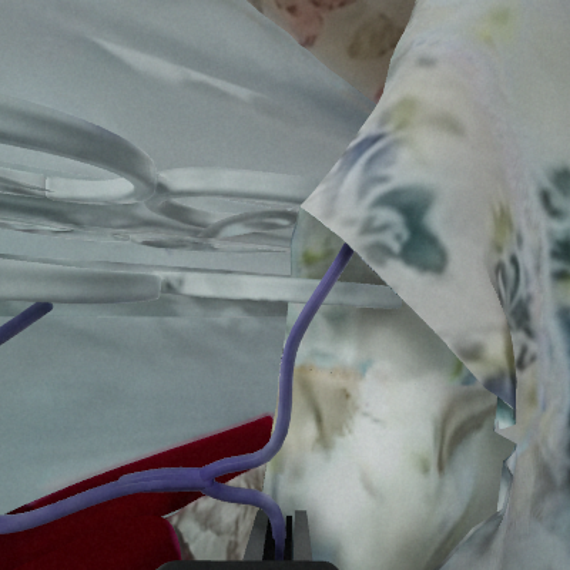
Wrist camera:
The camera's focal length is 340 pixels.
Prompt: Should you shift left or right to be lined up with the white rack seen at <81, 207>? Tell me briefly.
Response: Left!

